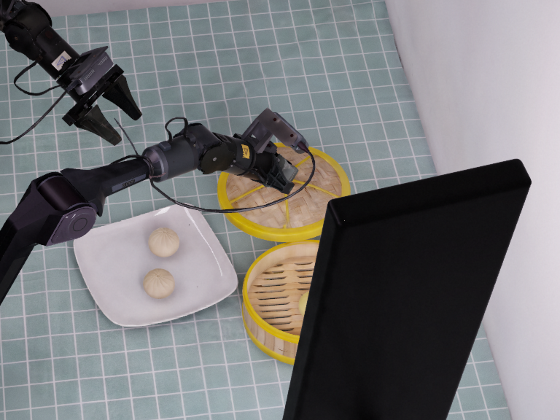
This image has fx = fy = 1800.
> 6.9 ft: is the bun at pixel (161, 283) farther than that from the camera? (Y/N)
Y.
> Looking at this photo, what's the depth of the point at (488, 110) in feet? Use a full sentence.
The point at (488, 110) appears at a camera distance of 9.0 ft.
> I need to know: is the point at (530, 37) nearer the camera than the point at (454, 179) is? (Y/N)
N.
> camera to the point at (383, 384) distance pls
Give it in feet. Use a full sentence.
The image puts the point at (383, 384) at a depth of 6.0 ft.
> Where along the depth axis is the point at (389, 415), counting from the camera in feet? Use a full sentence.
In this image, the depth of the point at (389, 415) is roughly 6.2 ft.
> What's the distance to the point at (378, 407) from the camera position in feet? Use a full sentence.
The z-distance from the camera to the point at (378, 407) is 6.1 ft.
